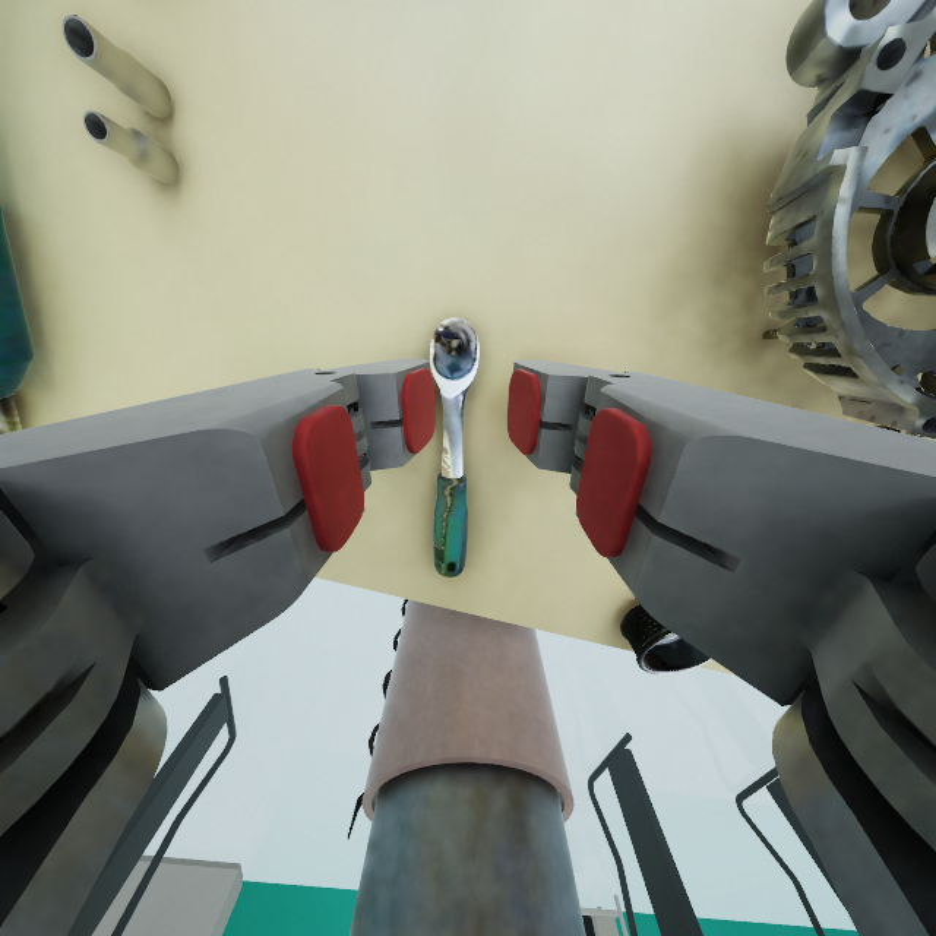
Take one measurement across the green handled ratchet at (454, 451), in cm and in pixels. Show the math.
Real size ≈ 14.9 cm
Edge pixels: (454, 317), (454, 577)
Apparent size = 577 - 317 = 260 px
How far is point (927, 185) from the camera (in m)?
0.10
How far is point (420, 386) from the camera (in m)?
0.11
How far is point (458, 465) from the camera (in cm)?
16.5
